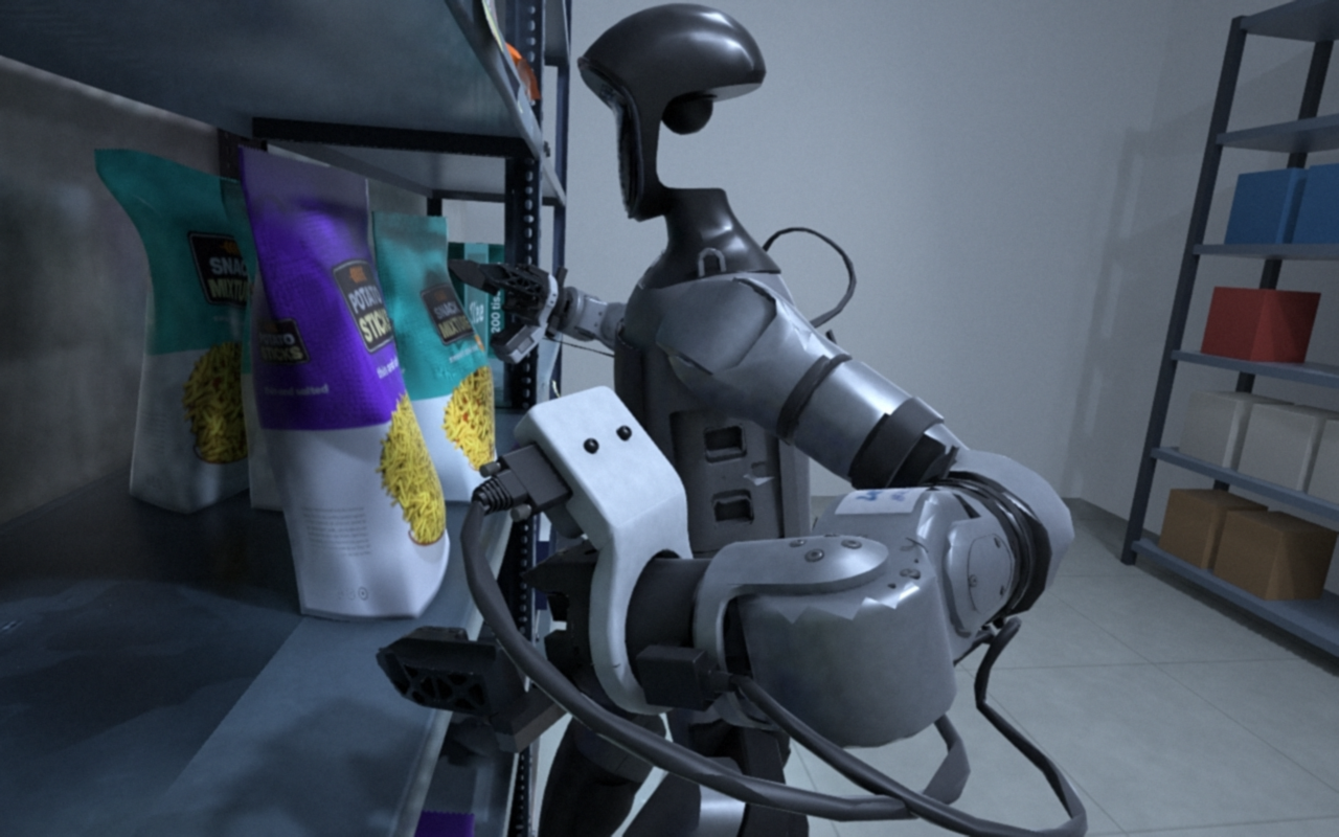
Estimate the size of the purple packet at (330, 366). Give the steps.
Physical span ≈ 27.7 cm
Edges: (283, 157), (387, 621)
Apparent span = √((387 − 283)² + (621 − 157)²) = 476 px
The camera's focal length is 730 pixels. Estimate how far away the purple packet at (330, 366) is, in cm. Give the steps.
Distance from the camera = focal length × physical span / apparent span = 730 × 27.7 / 476 = 42.5 cm
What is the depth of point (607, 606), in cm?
24.8
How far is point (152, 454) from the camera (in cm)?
61.3
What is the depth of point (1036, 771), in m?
1.668
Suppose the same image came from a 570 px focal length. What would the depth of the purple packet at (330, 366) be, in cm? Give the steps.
Distance from the camera = focal length × physical span / apparent span = 570 × 27.7 / 476 = 33.2 cm
